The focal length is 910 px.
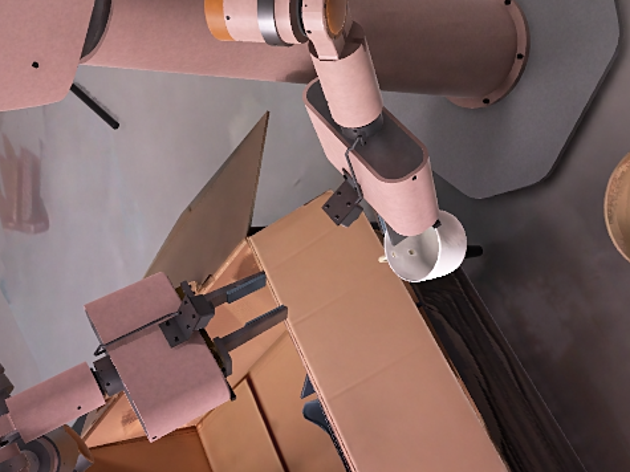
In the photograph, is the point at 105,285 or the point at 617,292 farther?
the point at 105,285

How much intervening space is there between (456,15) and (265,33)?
2.850 ft

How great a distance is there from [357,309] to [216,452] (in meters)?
0.660

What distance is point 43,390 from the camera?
0.799 meters

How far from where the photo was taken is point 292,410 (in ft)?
4.704

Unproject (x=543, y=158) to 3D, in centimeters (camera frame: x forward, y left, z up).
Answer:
(155.1, -38.5, 13.1)

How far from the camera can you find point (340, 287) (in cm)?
105.7

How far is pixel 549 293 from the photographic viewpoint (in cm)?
157.8

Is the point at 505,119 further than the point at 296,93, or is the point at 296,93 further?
the point at 296,93

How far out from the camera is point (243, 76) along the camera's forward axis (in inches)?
49.86

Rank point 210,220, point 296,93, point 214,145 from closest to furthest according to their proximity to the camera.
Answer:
point 210,220 < point 296,93 < point 214,145

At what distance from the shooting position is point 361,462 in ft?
3.259

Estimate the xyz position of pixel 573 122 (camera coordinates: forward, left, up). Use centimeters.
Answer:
(150.6, -42.3, 18.6)

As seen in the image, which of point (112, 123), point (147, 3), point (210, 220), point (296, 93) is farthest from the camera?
point (112, 123)

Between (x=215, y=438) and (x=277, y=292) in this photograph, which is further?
(x=215, y=438)

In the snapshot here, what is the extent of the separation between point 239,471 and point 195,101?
109.9cm

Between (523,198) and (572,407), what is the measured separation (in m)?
0.368

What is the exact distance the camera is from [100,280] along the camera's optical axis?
2.733 meters

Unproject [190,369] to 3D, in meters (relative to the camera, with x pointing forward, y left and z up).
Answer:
(0.817, 0.113, -0.121)

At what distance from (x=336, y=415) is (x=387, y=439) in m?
0.065

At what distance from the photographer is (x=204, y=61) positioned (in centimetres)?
118.5

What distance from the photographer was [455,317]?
52.98 inches

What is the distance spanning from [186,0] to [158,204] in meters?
1.410
